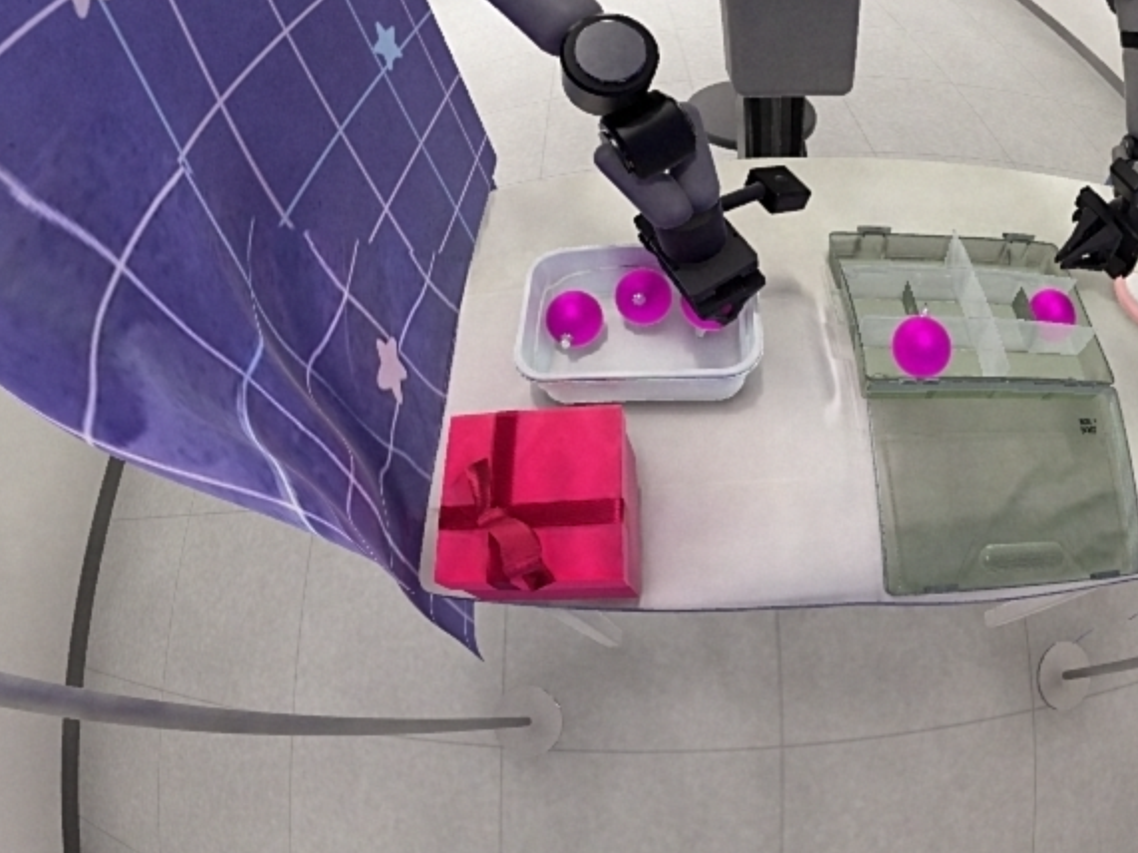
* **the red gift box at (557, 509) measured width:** 15 cm
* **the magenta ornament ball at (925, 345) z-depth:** 43 cm
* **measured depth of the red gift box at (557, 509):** 42 cm
